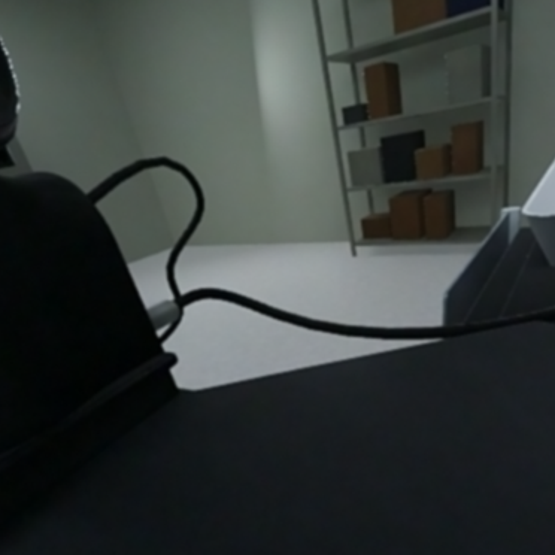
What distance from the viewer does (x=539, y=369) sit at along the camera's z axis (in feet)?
0.44

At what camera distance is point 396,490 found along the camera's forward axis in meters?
0.10

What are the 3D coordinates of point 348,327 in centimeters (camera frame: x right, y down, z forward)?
(4.3, 3.1, 22.8)

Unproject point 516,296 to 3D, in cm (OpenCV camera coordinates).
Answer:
(15.8, 1.3, 24.1)

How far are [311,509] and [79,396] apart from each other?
0.10 metres

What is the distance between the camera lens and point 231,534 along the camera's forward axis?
105mm

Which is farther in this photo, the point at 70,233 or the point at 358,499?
the point at 70,233

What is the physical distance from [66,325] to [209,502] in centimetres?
8.6

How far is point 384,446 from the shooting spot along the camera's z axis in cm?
11.9

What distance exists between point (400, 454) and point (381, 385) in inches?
1.59

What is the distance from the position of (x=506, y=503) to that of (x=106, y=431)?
14.8 cm

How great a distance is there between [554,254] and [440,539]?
0.832ft

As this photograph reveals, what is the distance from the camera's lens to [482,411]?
0.397ft

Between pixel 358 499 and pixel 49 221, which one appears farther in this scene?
pixel 49 221

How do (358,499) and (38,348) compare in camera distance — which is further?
(38,348)

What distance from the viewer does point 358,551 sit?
88 millimetres

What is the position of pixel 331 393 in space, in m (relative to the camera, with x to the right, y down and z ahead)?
(0.024, 0.049, 0.157)

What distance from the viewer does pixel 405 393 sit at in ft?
0.47

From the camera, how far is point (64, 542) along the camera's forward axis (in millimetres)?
122

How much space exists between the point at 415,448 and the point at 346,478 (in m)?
0.02

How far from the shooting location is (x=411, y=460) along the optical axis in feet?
0.36
